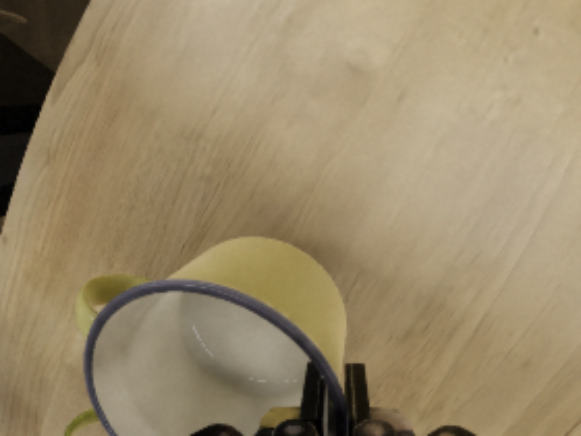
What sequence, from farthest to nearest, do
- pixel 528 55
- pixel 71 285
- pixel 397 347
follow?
pixel 71 285 → pixel 397 347 → pixel 528 55

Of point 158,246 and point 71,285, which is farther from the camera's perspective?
point 71,285

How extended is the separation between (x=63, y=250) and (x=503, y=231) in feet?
0.955

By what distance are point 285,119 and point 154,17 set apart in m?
0.104

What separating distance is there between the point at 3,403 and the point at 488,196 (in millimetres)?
456

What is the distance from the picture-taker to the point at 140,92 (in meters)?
0.262

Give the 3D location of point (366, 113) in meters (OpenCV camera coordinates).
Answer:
(0.041, -0.057, 0.241)

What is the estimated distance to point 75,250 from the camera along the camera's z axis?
297mm

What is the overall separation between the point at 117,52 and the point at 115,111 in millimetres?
37

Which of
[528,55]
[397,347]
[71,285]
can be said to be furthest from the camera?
[71,285]

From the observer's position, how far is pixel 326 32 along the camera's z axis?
23.4 cm

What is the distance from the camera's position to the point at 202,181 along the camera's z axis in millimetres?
267

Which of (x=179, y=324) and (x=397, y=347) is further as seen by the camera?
(x=397, y=347)

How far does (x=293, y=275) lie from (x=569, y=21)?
0.207 meters

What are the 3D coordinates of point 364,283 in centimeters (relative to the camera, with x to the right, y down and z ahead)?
(4.3, 3.9, 26.3)

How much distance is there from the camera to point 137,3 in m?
0.250

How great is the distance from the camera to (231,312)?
221mm

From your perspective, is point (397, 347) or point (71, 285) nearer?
point (397, 347)

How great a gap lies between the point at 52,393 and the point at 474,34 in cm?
41.4

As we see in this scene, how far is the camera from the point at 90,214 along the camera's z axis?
28.8 centimetres

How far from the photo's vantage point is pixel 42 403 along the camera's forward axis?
345mm

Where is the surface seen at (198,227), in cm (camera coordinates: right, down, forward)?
(-5.6, 0.6, 27.4)

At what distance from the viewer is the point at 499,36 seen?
21.7 centimetres
